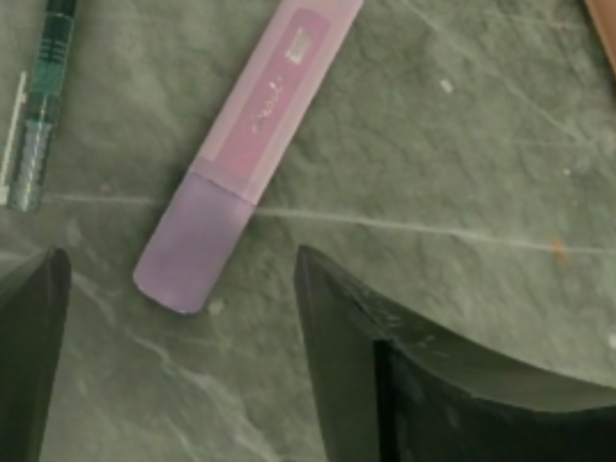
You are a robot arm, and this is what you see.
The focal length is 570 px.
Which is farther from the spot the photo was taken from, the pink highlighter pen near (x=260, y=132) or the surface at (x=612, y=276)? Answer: The surface at (x=612, y=276).
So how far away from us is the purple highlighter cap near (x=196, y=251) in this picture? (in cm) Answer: Approximately 17.4cm.
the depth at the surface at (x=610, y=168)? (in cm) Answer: Approximately 21.6cm.
